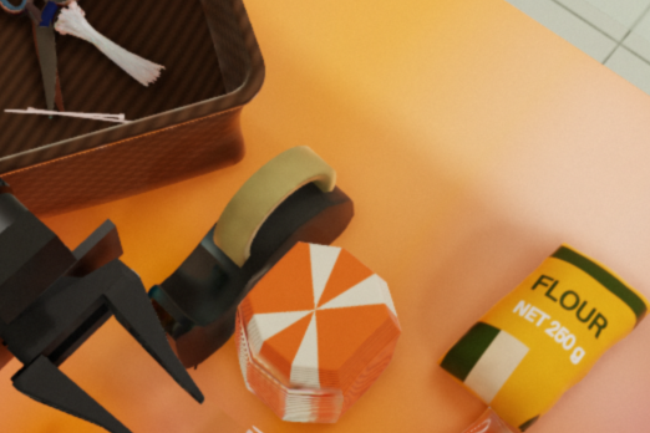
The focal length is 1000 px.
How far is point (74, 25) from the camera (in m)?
0.867
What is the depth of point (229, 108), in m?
0.723
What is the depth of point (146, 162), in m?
0.780
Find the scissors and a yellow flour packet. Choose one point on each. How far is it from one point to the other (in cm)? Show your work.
Scissors: at (42, 45), depth: about 86.9 cm
Yellow flour packet: at (518, 344), depth: about 74.8 cm
Gap across the image: about 46.6 cm
Depth gap = 86.9 - 74.8 = 12.1 cm
Total distance = sqrt(gap across the image^2 + depth gap^2) = sqrt(46.6^2 + 12.1^2) = 48.1 cm
